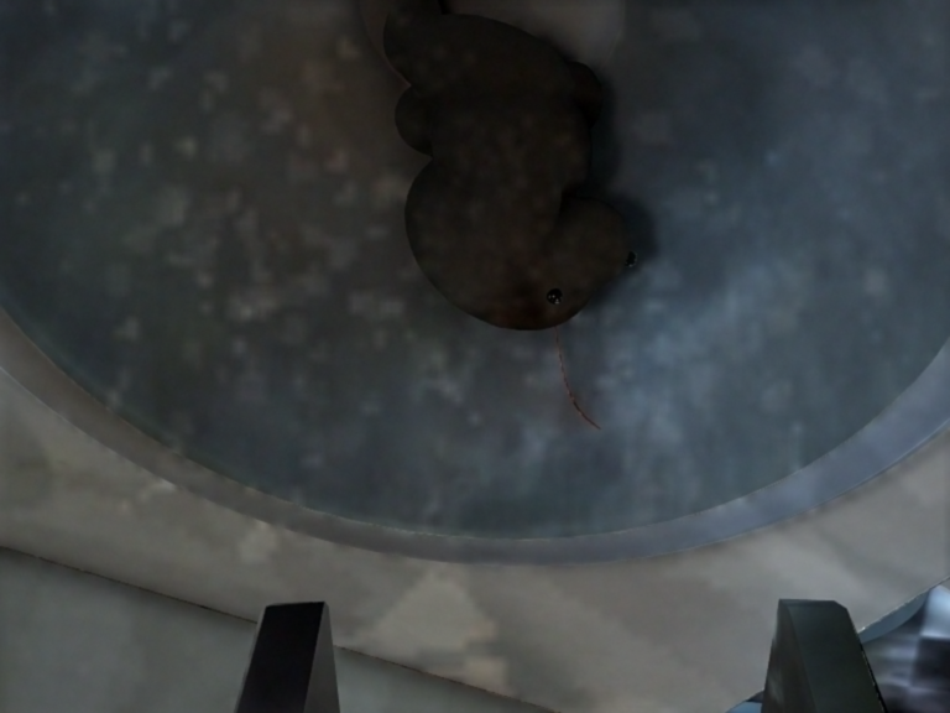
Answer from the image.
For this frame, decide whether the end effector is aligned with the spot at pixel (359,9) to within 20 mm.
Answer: no
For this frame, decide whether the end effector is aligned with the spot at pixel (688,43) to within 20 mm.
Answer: no
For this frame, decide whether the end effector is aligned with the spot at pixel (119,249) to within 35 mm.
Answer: no
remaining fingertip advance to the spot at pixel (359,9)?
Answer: approximately 125 mm
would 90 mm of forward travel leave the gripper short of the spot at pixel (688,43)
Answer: yes
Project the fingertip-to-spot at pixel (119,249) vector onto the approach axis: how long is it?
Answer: approximately 94 mm
